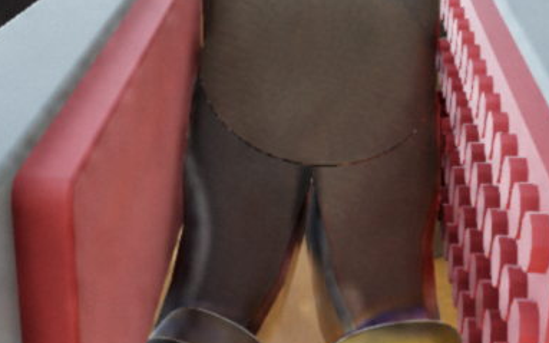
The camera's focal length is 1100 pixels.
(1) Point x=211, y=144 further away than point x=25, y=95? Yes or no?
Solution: yes
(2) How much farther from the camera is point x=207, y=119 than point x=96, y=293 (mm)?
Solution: 36
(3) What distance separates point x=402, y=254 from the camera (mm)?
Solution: 91
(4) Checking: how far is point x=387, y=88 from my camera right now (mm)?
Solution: 100
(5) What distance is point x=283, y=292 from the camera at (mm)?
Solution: 91
